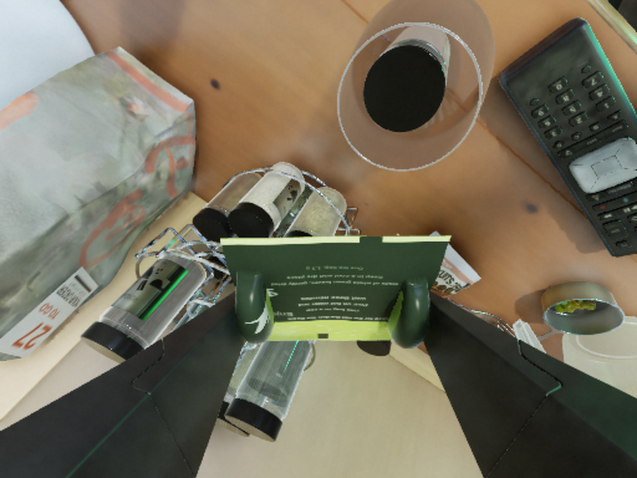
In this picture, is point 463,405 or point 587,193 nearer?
point 463,405

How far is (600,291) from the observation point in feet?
0.90

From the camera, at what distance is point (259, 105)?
0.28 metres

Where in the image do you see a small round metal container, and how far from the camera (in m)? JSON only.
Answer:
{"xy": [579, 319], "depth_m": 0.312}

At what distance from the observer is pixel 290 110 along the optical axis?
276 mm

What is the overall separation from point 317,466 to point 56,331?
317mm

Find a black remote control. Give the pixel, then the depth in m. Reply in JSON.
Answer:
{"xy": [571, 85], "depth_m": 0.175}

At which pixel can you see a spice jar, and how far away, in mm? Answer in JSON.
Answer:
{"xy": [266, 196], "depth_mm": 259}

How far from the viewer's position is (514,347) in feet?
0.21

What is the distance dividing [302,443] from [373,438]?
105mm

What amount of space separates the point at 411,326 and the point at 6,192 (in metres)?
0.28

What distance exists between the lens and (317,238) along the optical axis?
0.08 meters

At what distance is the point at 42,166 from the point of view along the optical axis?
211 millimetres

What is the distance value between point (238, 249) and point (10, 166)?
23.5cm

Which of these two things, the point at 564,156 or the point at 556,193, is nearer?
the point at 564,156

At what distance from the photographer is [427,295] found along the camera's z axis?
9.0 centimetres

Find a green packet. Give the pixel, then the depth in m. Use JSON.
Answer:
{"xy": [372, 290], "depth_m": 0.095}

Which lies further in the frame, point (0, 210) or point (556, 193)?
point (556, 193)

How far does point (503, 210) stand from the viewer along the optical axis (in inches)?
10.56

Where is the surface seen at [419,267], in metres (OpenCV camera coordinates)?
(0.032, 0.009, 0.087)

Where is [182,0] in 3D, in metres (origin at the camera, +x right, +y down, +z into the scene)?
(-0.120, -0.210, 0.244)
